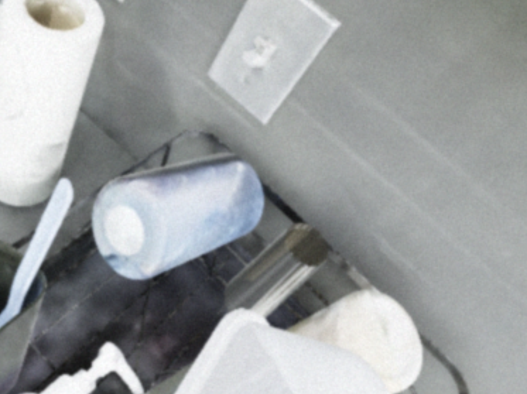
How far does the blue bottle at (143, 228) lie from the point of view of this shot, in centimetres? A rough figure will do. 38 cm
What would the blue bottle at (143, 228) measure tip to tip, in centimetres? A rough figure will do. 14 cm
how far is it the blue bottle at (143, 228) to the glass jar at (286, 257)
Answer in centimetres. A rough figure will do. 11 cm
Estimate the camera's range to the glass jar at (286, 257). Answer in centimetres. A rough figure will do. 41 cm
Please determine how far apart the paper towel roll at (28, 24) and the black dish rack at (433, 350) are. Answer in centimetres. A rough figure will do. 38 cm
